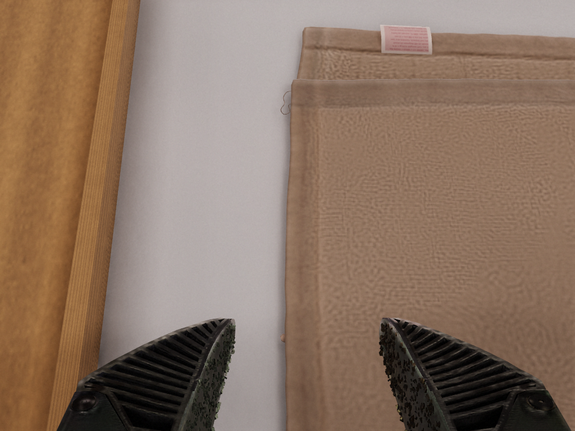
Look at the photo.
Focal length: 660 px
Prompt: Need depth of the wooden tray wall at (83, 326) from the camera.
[1] 42 centimetres
[2] 24 centimetres
Response: 2

Prompt: Want to know: pixel (30, 380) or pixel (415, 281), nearer the gripper tips?
[1] pixel (30, 380)
[2] pixel (415, 281)
Response: 2

Prompt: Sideways distance, fingertips to the wooden tray wall?
[1] left 8 centimetres
[2] right 8 centimetres
Response: 1

Prompt: Measured only along the gripper's pointing direction, how far away from the fingertips is pixel (292, 199)?
[1] 7 centimetres
[2] 11 centimetres
[3] 4 centimetres
[4] 3 centimetres
Response: 2

